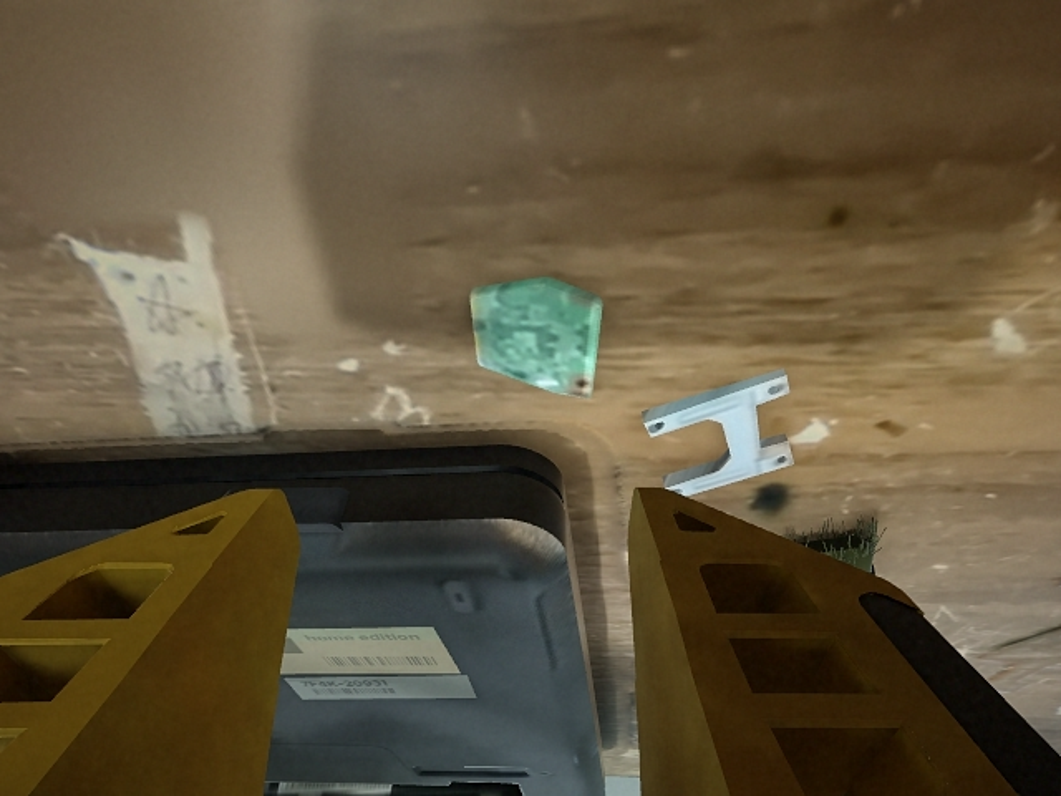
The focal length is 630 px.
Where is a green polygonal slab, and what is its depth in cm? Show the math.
Pixel: (523, 329)
Opposite edges: (472, 326), (598, 341)
Size in pixels = √((598 - 472)² + (341 - 326)²) = 127 px
Physical size ≈ 2.6 cm
Depth = focal length · physical size / size in pixels = 630 · 2.6 / 127 = 12.9 cm
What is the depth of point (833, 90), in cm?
9.7
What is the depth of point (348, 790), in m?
0.306
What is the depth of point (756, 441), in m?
0.149
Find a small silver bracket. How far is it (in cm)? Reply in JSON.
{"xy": [743, 460], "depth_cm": 15.3}
